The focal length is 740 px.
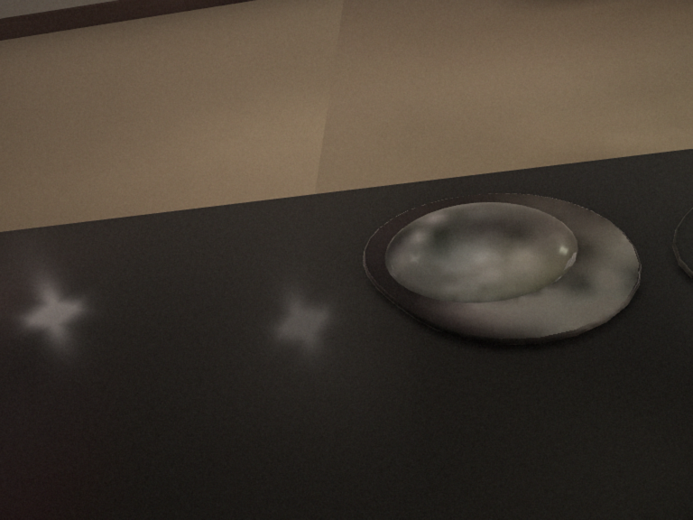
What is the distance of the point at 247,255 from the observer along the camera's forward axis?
21.6 centimetres

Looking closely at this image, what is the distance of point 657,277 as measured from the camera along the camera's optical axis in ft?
0.578

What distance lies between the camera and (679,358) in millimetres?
151

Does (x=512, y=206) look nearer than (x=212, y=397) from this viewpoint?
No

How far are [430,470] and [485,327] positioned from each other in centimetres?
4.2

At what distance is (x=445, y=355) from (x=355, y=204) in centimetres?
8.2

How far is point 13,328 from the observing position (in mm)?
201

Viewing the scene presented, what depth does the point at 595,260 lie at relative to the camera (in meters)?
0.183

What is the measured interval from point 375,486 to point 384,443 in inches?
0.41

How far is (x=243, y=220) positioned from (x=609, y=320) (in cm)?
11.9

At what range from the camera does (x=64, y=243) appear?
24.1cm

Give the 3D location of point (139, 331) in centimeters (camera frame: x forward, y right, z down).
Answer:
(19.0, -5.3, 1.8)

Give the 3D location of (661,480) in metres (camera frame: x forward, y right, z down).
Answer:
(0.126, 0.054, 0.038)

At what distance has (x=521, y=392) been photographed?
5.90 inches

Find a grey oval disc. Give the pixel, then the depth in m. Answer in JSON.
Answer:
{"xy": [548, 277], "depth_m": 0.178}

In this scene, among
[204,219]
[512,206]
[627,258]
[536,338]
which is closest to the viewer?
[536,338]

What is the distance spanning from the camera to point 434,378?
0.157 meters

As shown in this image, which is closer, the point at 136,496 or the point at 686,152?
the point at 136,496
